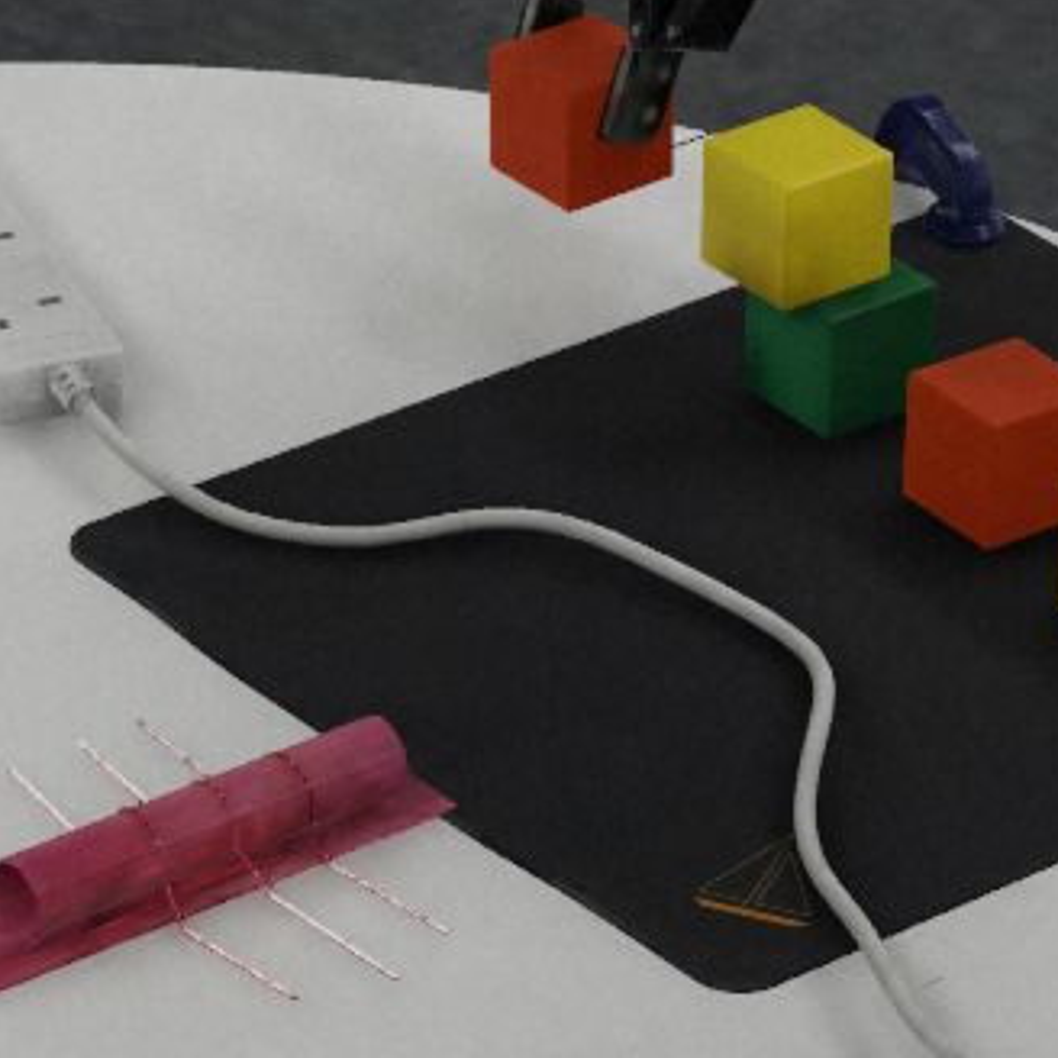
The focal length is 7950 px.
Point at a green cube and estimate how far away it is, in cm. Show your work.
Location: (791, 359)
Edge pixels: (745, 376), (934, 329)
Size in the image = sqrt((934 - 745)^2 + (376 - 329)^2) = 195 px
Actual size ≈ 7.2 cm
Distance = focal length * actual size / size in the image = 7950 * 7.2 / 195 = 293.5 cm
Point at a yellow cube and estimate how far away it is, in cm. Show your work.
Location: (785, 214)
Edge pixels: (703, 206), (889, 206)
Size in the image = 889 - 703 = 186 px
Actual size ≈ 6.7 cm
Distance = focal length * actual size / size in the image = 7950 * 6.7 / 186 = 286.4 cm
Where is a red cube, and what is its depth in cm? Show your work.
Location: (533, 101)
Edge pixels: (549, 29), (605, 199)
Size in the image = sqrt((605 - 549)^2 + (199 - 29)^2) = 179 px
Actual size ≈ 6.8 cm
Distance = focal length * actual size / size in the image = 7950 * 6.8 / 179 = 302.0 cm
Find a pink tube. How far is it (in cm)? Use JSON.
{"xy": [114, 885], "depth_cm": 255.9}
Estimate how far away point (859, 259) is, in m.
2.85
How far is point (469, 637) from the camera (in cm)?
273.1
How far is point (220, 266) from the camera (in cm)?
297.3
